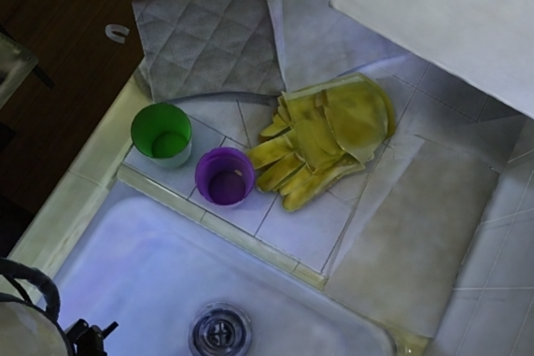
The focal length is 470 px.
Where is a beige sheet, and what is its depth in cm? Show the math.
Pixel: (410, 287)
Edges: (375, 320), (445, 147)
Size in pixels = √((445 - 375)² + (320 - 147)²) = 187 px
Physical size ≈ 28.3 cm
Distance from the camera = focal length × physical size / size in pixels = 470 × 28.3 / 187 = 71.1 cm
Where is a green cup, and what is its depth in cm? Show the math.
Pixel: (167, 142)
Edges: (161, 103), (161, 165)
Size in pixels = 165 - 103 = 62 px
Physical size ≈ 8.2 cm
Distance from the camera = focal length × physical size / size in pixels = 470 × 8.2 / 62 = 62.2 cm
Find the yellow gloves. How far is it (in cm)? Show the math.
Pixel: (320, 111)
Edges: (259, 169), (384, 92)
Size in pixels = √((384 - 259)² + (169 - 92)²) = 147 px
Physical size ≈ 22.8 cm
Distance from the camera = focal length × physical size / size in pixels = 470 × 22.8 / 147 = 72.9 cm
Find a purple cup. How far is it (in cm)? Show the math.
Pixel: (219, 190)
Edges: (203, 197), (246, 155)
Size in pixels = √((246 - 203)² + (197 - 155)²) = 60 px
Physical size ≈ 7.8 cm
Distance from the camera = focal length × physical size / size in pixels = 470 × 7.8 / 60 = 61.1 cm
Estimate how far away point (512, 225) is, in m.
0.61
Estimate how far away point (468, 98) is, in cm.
75.1
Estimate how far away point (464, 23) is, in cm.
31.3
